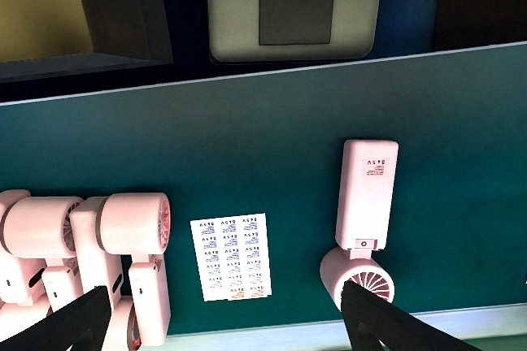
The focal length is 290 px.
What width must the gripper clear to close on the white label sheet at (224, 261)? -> 3.3 inches
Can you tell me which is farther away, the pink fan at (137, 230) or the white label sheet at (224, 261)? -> the white label sheet
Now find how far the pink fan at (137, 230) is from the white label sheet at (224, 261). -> 4.8 inches
